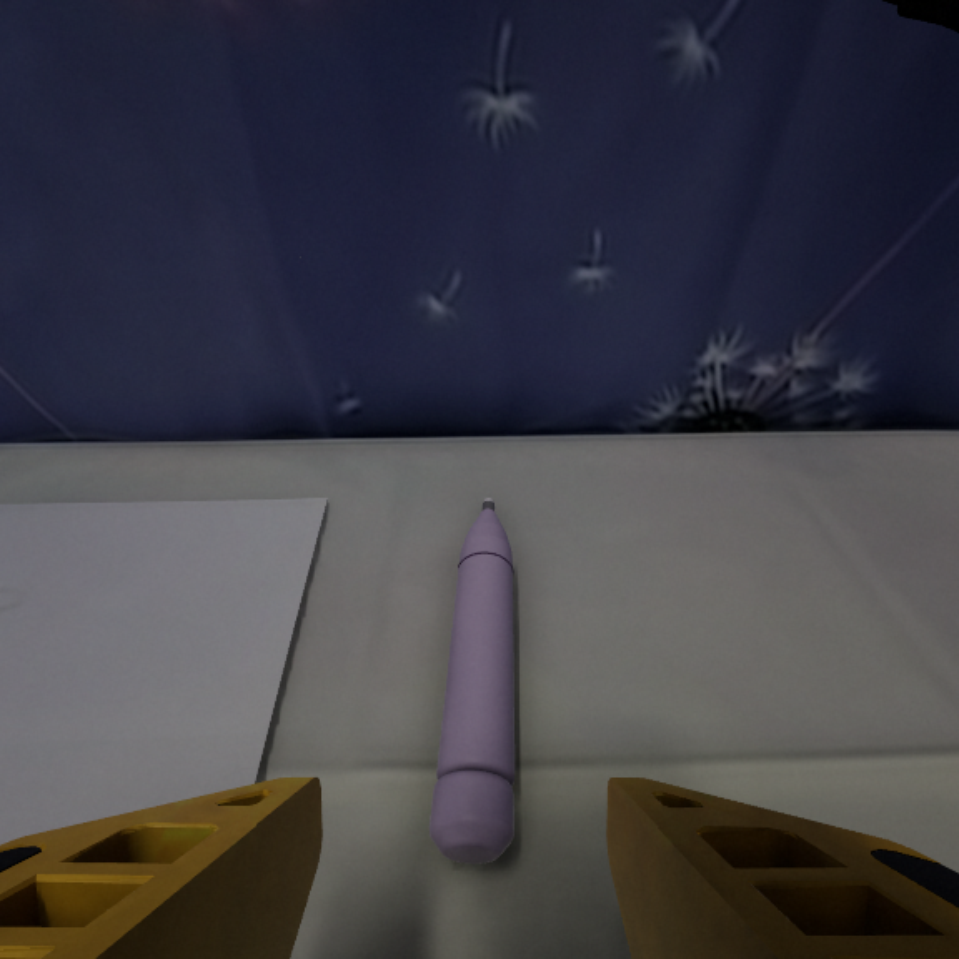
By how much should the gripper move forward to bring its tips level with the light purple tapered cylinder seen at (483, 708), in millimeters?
60 mm from the fingertips.
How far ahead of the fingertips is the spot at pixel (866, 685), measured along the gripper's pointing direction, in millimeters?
91 mm from the fingertips.
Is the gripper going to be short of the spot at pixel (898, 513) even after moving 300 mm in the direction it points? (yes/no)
No
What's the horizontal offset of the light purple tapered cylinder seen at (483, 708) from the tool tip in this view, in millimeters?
Approximately 4 mm to the right.
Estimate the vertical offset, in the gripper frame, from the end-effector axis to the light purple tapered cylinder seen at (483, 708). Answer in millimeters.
In the gripper frame, the vertical correction needed to align with the light purple tapered cylinder seen at (483, 708) is 18 mm down.
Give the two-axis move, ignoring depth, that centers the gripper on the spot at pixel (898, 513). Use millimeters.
About 210 mm to the right and 18 mm up.
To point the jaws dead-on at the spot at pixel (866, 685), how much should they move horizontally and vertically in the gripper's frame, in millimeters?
The alignment correction needed for the spot at pixel (866, 685) in gripper coordinates is 137 mm to the right and 28 mm down.
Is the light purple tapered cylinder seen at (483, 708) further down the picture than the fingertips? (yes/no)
No.
